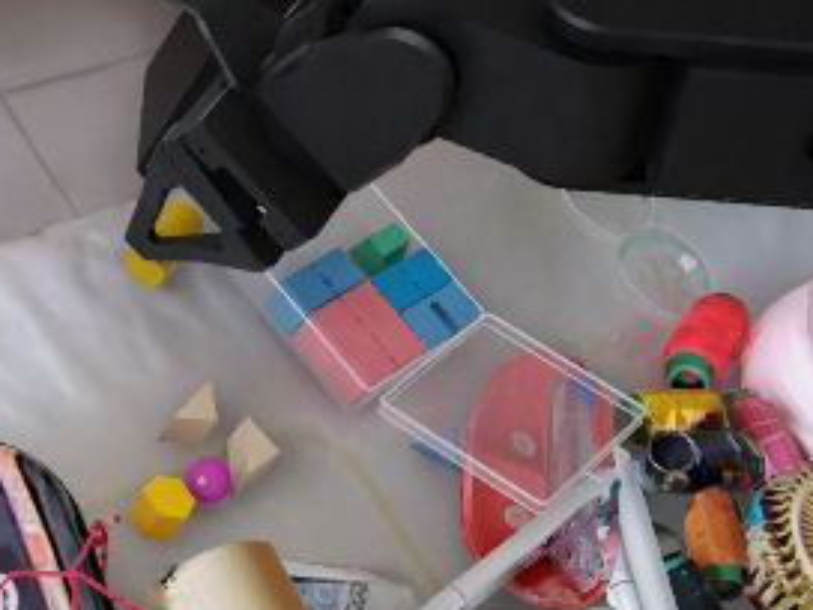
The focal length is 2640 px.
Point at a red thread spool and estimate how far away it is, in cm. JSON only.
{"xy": [703, 345], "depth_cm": 120.5}
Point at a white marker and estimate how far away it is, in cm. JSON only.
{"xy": [551, 533], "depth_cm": 111.0}
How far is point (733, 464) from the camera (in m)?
1.17
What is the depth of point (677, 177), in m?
0.97
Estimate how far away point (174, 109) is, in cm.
164.8
